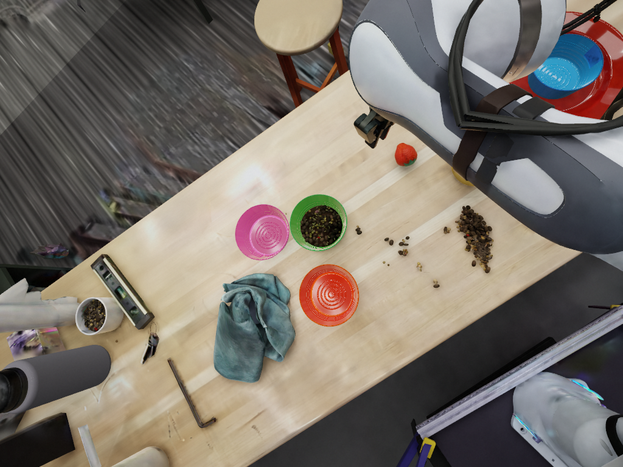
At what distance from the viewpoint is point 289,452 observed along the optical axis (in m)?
1.534

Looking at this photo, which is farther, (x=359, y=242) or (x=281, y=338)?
(x=359, y=242)

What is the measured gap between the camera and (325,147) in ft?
2.381

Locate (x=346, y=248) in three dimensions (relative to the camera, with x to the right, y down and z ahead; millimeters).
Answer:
(74, 32, 679)

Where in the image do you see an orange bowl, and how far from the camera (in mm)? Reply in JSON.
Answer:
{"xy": [331, 304], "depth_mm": 662}

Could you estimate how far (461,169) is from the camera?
232 mm

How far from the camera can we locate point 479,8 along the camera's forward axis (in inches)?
9.25

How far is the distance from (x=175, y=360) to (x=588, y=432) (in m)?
0.775

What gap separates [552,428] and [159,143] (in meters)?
2.161

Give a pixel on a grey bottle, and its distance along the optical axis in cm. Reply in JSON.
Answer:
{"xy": [63, 366], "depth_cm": 62.5}

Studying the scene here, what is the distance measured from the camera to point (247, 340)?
0.613 m

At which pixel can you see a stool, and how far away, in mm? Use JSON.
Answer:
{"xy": [281, 21], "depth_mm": 1192}

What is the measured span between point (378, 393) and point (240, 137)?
5.045 feet

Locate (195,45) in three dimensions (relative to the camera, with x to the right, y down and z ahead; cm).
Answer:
(-73.7, -119.7, 203.7)

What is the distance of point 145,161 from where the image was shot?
6.475ft

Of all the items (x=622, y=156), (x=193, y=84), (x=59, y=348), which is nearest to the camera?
(x=622, y=156)

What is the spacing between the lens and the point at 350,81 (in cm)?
74.0

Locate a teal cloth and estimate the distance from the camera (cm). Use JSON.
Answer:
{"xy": [238, 346], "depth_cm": 62.9}

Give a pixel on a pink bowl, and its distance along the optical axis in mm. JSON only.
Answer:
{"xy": [269, 239], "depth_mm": 710}

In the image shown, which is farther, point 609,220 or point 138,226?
point 138,226

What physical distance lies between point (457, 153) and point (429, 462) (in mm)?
1645

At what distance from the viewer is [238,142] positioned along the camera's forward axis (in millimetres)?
1861
